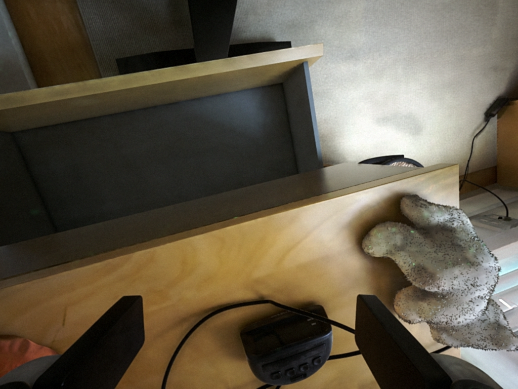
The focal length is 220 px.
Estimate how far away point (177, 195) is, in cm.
65.8
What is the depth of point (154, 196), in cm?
64.6
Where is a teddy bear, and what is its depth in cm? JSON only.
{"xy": [450, 247], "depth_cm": 21.6}
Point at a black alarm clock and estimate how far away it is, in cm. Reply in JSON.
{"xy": [287, 336], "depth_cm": 23.9}
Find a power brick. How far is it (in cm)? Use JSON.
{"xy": [491, 110], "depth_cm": 114.7}
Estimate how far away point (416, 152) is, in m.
1.136
